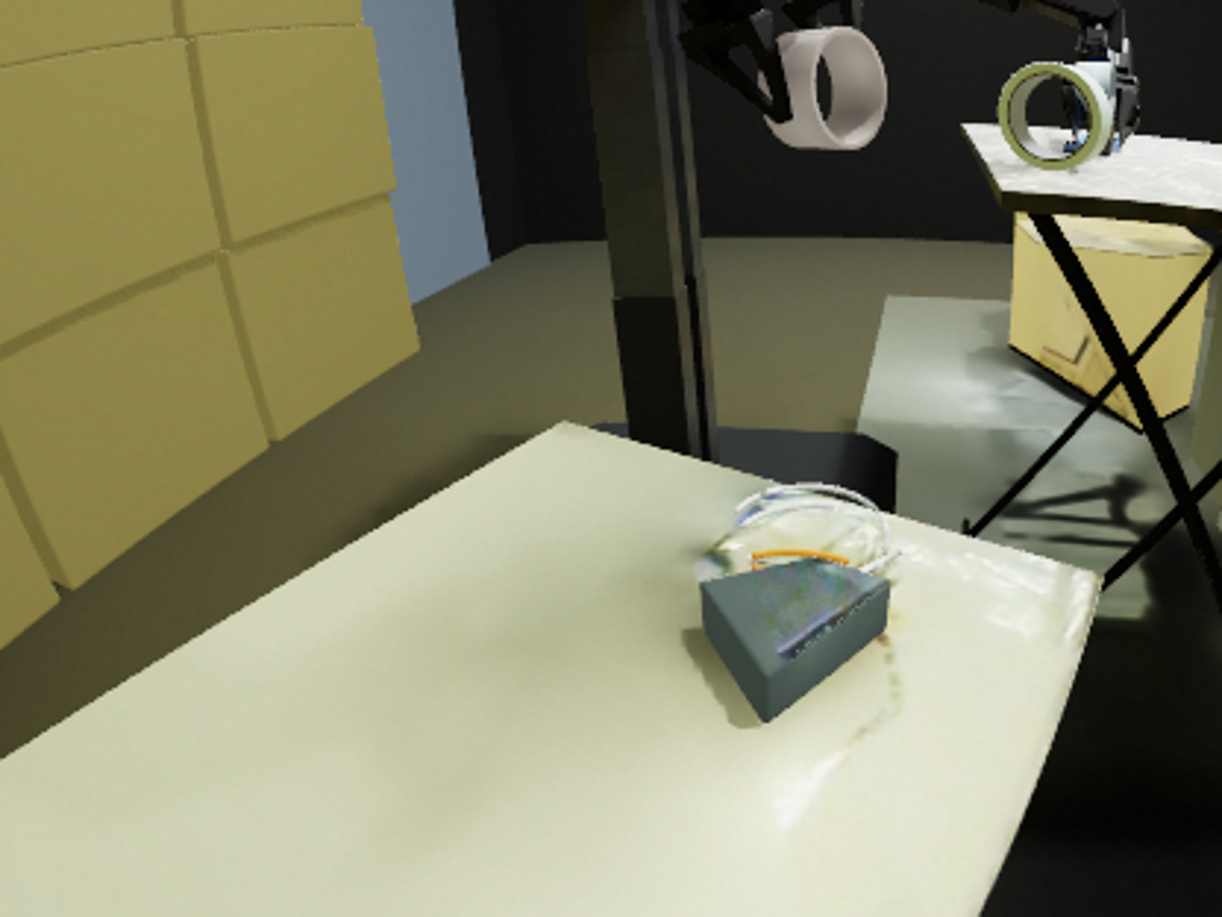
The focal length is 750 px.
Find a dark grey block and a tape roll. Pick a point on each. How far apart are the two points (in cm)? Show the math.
Dark grey block: at (800, 636), depth ≈ 29.6 cm
Tape roll: at (859, 69), depth ≈ 47.7 cm
Gap across the image ≈ 35.3 cm
Depth gap = 47.7 - 29.6 = 18.1 cm
Distance = sqrt(gap across the image^2 + depth gap^2) = sqrt(35.3^2 + 18.1^2) = 39.7 cm
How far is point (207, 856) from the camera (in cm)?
23.6
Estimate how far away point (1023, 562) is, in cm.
36.6
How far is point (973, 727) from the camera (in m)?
0.275
